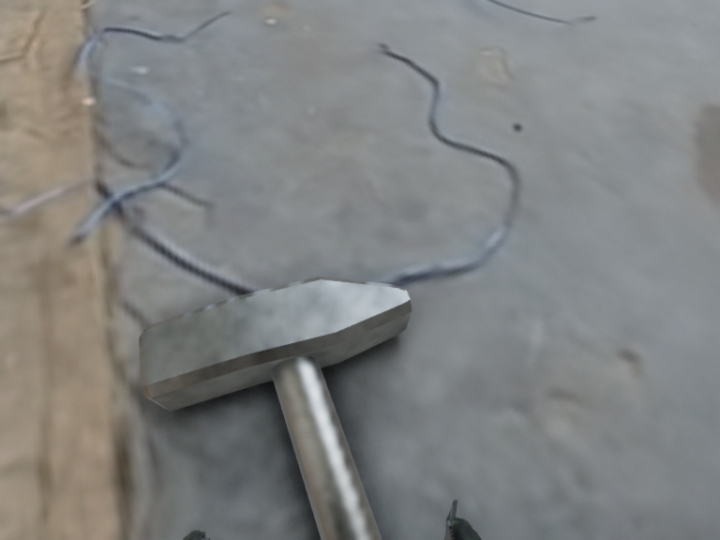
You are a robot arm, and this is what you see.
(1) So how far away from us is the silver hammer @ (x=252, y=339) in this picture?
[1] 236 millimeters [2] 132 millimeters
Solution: 2
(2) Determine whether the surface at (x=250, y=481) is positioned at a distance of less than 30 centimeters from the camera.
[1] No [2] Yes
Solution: 2
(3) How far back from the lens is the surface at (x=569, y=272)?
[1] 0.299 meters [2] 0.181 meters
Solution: 2
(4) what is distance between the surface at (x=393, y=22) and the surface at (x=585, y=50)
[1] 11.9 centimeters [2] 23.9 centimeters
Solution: 1
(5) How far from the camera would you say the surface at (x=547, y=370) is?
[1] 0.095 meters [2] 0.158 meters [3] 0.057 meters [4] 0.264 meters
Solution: 2
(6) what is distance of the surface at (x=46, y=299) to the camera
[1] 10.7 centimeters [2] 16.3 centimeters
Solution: 2
